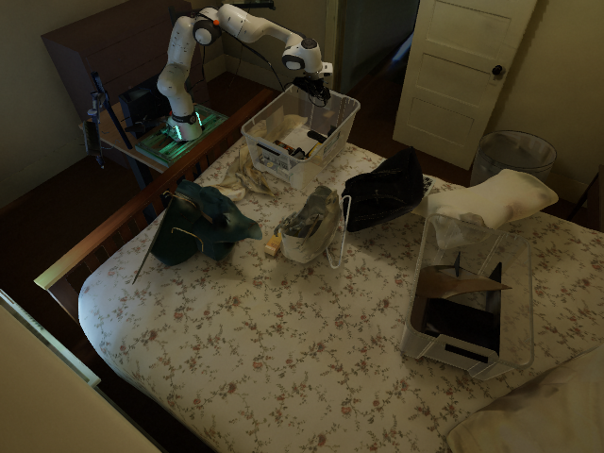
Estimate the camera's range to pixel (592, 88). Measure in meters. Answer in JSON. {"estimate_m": 2.54}
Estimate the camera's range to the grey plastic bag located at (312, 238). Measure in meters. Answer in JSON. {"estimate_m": 1.66}
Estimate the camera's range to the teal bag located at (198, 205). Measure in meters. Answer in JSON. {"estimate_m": 1.60}
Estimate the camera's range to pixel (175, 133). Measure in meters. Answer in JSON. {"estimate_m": 2.16}
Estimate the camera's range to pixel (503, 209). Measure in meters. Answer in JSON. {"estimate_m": 1.66}
